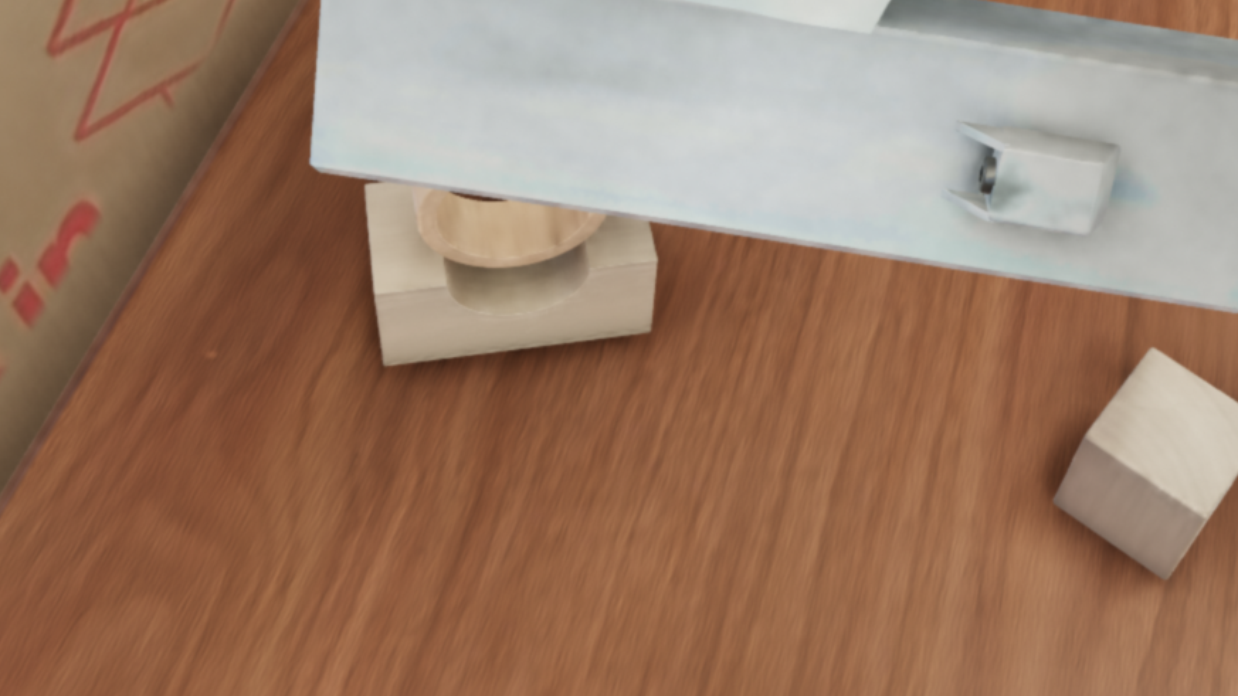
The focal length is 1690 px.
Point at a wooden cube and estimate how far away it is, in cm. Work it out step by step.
Pixel: (1150, 461)
Edges: (1104, 539), (1208, 384)
Size in pixels = sqrt((1208 - 1104)**2 + (539 - 384)**2) = 187 px
True size ~ 4.0 cm
Distance from the camera = focal length * true size / size in pixels = 1690 * 4.0 / 187 = 36.1 cm
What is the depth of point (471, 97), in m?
0.234
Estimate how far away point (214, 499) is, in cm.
35.3
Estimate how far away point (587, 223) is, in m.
0.360
